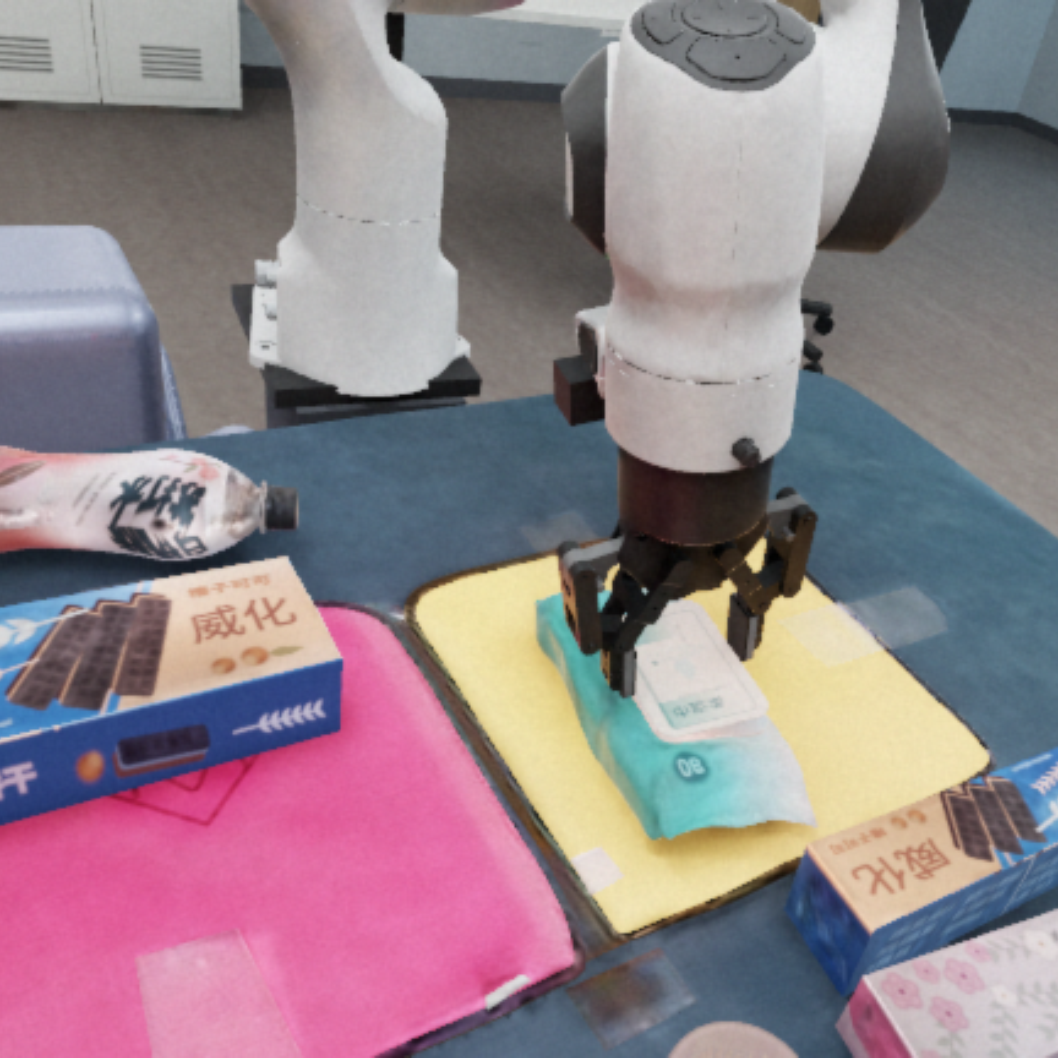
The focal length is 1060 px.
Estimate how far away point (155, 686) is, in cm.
50.1
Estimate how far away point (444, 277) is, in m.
0.88
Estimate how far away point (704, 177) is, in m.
0.38
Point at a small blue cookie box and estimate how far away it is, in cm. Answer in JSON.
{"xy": [966, 858], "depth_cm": 51.6}
